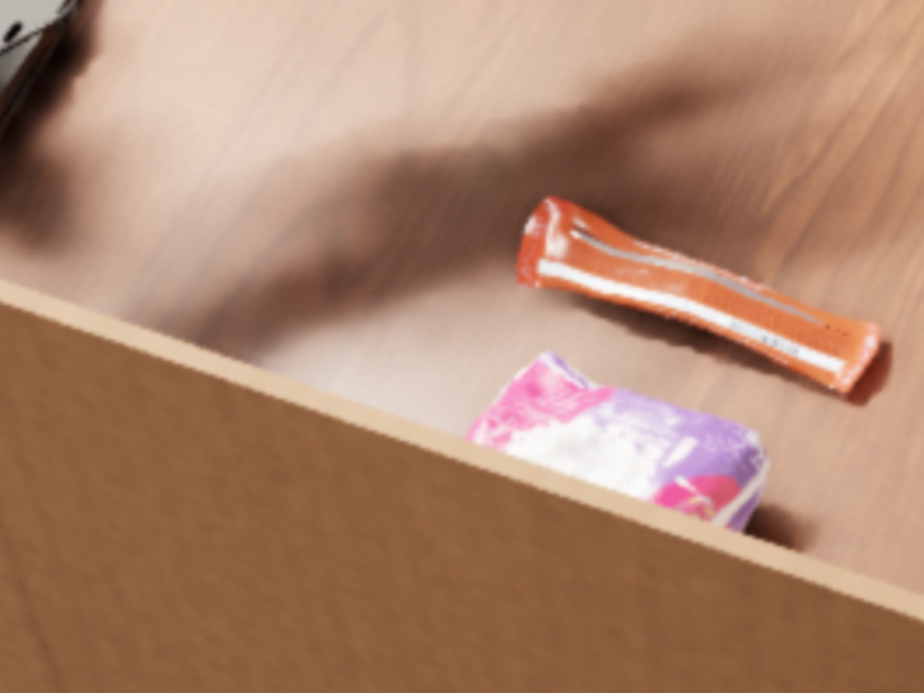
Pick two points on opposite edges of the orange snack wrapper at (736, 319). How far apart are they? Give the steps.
Actual span ≈ 18.4 cm
Edge pixels: (525, 235), (862, 370)
Apparent span = √((862 − 525)² + (370 − 235)²) = 363 px
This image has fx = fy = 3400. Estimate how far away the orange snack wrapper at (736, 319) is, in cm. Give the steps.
Distance from the camera = focal length × actual span ÷ apparent span = 3400 × 18.4 ÷ 363 = 172.3 cm
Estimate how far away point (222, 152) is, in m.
1.75
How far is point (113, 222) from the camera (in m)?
1.74
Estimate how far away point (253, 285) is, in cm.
170.2
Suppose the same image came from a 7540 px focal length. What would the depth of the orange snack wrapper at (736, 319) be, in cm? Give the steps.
Distance from the camera = focal length × actual span ÷ apparent span = 7540 × 18.4 ÷ 363 = 382.2 cm
